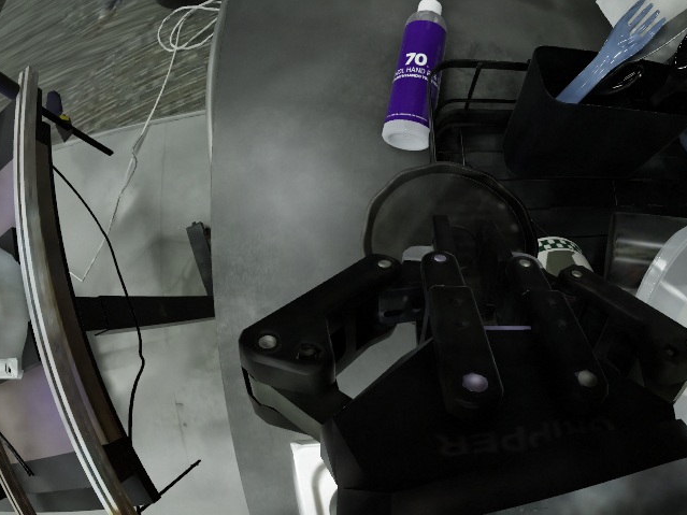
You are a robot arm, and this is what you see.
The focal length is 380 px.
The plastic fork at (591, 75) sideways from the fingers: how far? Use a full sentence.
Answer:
Seen from the wrist camera, the plastic fork at (591, 75) is offset from the fingertips by 118 millimetres right.
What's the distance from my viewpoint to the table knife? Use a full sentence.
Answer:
Along the camera's viewing axis, the table knife is 189 millimetres out.
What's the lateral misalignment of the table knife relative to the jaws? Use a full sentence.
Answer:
Lining my fingers up with the table knife takes a sideways move of 178 millimetres right.
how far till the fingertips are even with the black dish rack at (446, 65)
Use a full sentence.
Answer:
The gripper's remaining advance to be level with the black dish rack at (446, 65) is 132 millimetres.
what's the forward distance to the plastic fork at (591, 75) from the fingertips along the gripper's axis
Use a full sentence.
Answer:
Measured along the approach axis, the fingertips are short of the plastic fork at (591, 75) by 120 millimetres.
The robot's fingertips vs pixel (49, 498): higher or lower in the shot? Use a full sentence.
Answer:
In the shot, the robot's fingertips appear higher than pixel (49, 498).
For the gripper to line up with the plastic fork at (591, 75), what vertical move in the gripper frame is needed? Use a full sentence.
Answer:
On the wrist cam picture, the plastic fork at (591, 75) is away from where the fingers aim, vertically, by 76 millimetres up.
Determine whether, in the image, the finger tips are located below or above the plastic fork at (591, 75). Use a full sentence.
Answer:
In the image, the finger tips are below the plastic fork at (591, 75).
